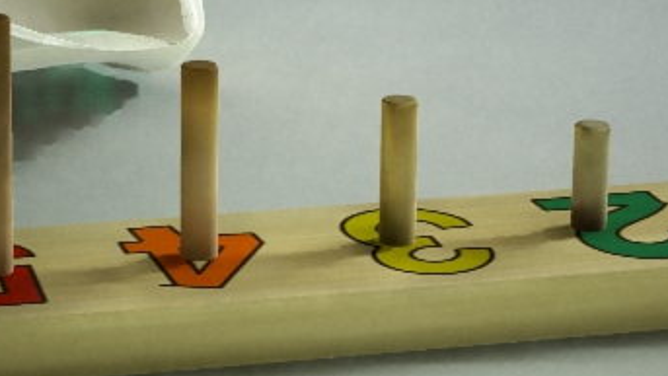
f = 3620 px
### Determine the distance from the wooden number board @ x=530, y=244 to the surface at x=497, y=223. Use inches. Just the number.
0.6

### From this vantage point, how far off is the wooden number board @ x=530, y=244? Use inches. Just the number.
28.4

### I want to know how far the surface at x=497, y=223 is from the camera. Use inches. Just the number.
28.9

